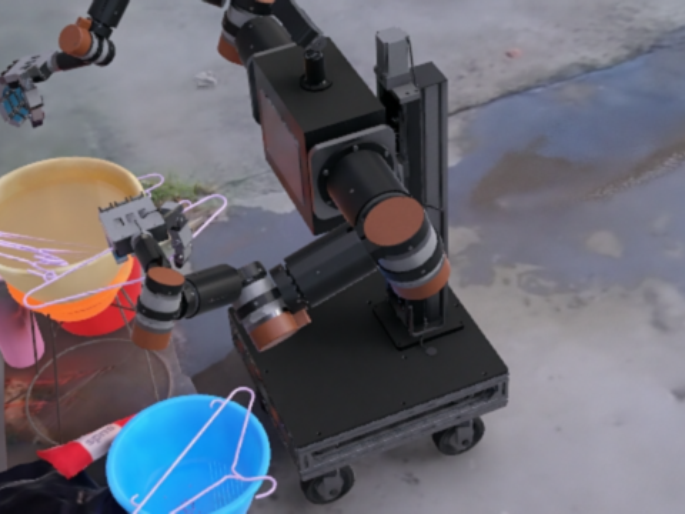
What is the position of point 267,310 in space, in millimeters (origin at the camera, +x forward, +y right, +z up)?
(2334, -138, -99)

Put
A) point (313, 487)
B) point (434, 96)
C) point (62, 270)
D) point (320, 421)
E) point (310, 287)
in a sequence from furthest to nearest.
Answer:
point (313, 487) > point (320, 421) > point (434, 96) > point (62, 270) > point (310, 287)

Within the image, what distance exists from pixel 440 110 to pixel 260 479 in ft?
2.943

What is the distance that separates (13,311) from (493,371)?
3.857 feet

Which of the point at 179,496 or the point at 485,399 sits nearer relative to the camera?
the point at 179,496

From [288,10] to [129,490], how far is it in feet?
3.606

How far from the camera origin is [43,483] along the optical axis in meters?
2.779

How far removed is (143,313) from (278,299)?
30.6 cm

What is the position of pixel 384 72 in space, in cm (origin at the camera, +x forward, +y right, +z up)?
(270.4, 9.0, 39.4)

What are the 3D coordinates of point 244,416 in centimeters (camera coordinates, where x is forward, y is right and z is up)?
(282.1, -21.8, -35.5)

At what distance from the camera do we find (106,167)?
111.71 inches

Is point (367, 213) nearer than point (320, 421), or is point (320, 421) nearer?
point (367, 213)

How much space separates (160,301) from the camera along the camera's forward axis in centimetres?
214.2

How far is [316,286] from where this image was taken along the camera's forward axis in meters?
2.330

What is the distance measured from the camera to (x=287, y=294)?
2.330 m

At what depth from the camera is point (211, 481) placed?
2.873m

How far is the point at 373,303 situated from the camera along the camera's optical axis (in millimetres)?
3328

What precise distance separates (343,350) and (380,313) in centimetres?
14.9

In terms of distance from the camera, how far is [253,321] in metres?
2.336

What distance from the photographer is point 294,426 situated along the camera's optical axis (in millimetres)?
3037

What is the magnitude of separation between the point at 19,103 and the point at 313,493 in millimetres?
1256

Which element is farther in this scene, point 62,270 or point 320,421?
point 320,421

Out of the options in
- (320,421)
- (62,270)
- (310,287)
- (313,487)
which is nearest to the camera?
(310,287)
